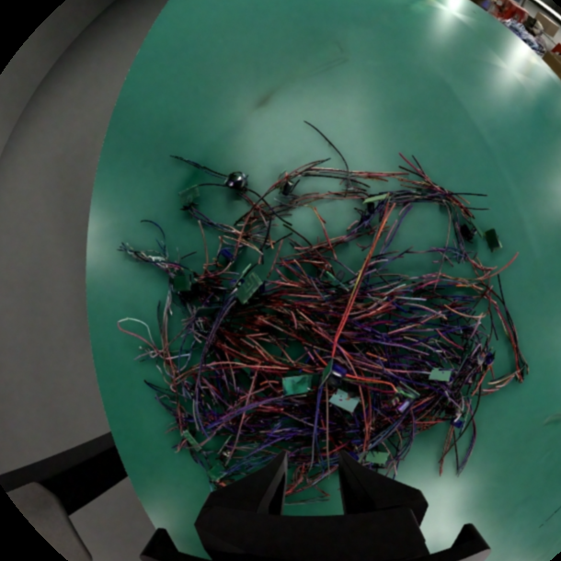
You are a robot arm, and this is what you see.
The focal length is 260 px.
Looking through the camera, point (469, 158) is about 23.6cm away.
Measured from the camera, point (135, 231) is 27.7cm away.
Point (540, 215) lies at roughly 20.8cm from the camera.
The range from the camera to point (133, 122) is 32.3cm.
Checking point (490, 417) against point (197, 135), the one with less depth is point (490, 417).
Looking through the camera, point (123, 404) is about 24.2cm away.
